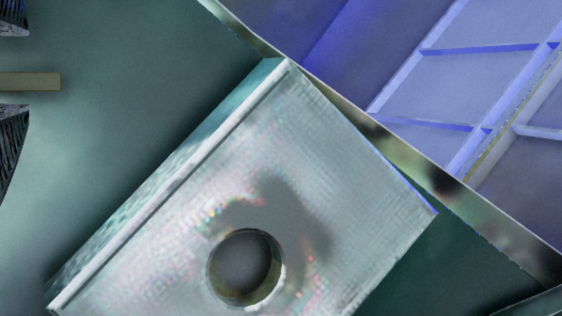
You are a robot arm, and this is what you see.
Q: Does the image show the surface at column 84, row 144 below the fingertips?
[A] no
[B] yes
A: B
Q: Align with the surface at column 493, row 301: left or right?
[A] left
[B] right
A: B
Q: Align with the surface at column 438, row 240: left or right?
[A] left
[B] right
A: B
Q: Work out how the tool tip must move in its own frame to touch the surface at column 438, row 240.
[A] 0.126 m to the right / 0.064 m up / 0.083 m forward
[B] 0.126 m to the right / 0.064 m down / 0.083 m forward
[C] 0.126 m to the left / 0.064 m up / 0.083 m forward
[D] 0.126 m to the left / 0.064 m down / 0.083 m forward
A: B
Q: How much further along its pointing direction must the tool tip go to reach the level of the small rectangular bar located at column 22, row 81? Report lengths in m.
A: 0.017 m
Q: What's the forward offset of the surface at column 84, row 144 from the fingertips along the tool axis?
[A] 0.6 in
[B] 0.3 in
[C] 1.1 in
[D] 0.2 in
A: C
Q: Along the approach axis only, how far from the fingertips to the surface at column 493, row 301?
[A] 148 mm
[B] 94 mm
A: B
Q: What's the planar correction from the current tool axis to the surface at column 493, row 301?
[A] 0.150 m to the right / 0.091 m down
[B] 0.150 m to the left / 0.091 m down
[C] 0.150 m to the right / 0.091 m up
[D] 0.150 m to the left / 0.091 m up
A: A
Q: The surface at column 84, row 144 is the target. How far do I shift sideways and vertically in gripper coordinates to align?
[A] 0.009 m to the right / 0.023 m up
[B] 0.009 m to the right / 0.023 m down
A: B
